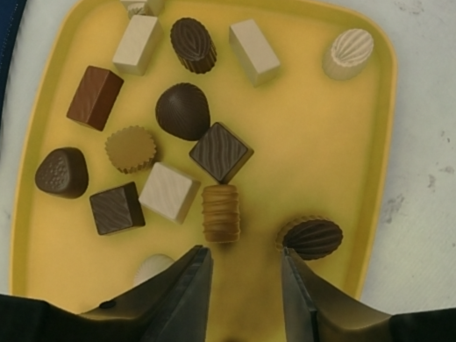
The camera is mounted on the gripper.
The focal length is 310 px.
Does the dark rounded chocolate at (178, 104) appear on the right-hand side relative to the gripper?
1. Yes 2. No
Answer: 2
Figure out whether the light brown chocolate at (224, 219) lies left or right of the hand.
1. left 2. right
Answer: 1
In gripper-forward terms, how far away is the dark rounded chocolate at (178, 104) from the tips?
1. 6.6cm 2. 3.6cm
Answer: 1
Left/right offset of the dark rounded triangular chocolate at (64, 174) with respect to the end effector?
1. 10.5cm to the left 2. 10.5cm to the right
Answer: 1
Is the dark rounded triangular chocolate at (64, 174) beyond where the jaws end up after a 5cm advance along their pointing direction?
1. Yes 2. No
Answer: 2
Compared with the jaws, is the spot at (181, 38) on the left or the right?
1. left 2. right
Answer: 1
